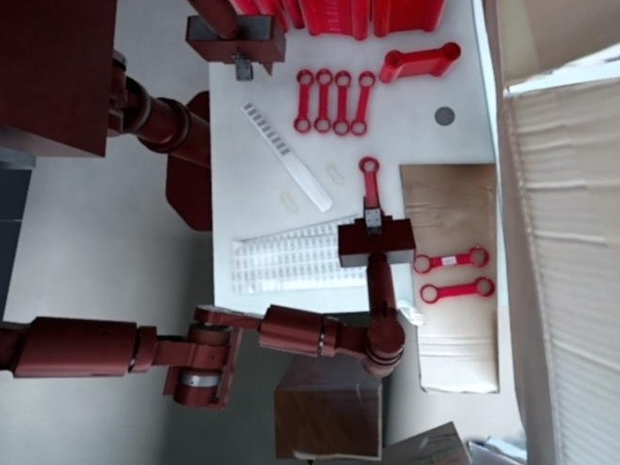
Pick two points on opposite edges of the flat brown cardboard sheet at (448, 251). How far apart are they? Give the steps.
True size ≈ 47.5 cm
Endpoints: (447, 163), (451, 392)
Apparent size = √((451 − 447)² + (392 − 163)²) = 229 px
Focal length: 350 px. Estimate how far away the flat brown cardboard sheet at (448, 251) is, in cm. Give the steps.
Distance = focal length × true size / apparent size = 350 × 47.5 / 229 = 72.6 cm
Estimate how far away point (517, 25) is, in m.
0.29
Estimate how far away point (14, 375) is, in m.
0.42
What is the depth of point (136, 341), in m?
0.50
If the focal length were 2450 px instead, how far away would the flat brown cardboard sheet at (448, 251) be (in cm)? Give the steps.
Distance = focal length × true size / apparent size = 2450 × 47.5 / 229 = 508.2 cm
